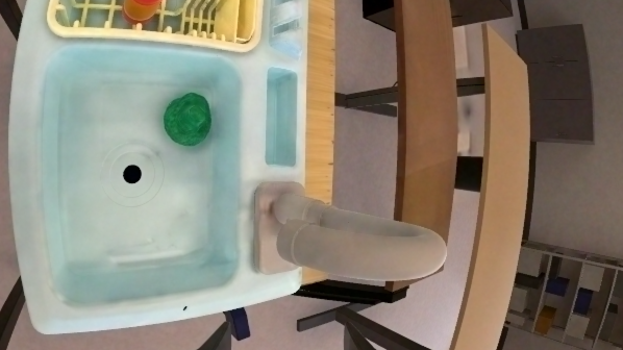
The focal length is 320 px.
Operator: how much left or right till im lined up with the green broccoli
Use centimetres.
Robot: left by 10 cm
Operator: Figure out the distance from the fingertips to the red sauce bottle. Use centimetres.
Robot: 25 cm
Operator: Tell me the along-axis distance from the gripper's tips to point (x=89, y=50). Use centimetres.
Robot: 7 cm
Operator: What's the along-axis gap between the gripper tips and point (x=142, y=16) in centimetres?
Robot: 10 cm
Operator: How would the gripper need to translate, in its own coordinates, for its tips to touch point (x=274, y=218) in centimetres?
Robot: left by 1 cm, then up by 4 cm, then forward by 15 cm
